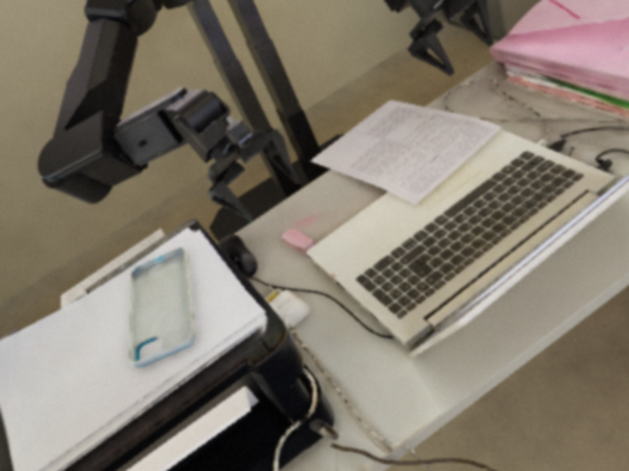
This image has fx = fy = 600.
- closer to camera (the white printed pages at (403, 149) vs the open laptop at (380, 260)): the open laptop
- the grey phone case at (158, 276) compared to the spot at (176, 82), nearer: the grey phone case at (158, 276)
- depth reading for the spot at (555, 80): 40.0 inches
- distance between the white printed pages at (403, 149) and the open laptop at (380, 260): 10.2 inches
- camera range to the spot at (59, 228): 97.9 inches
- Distance (the spot at (213, 314), the grey phone case at (158, 276)): 4.7 inches
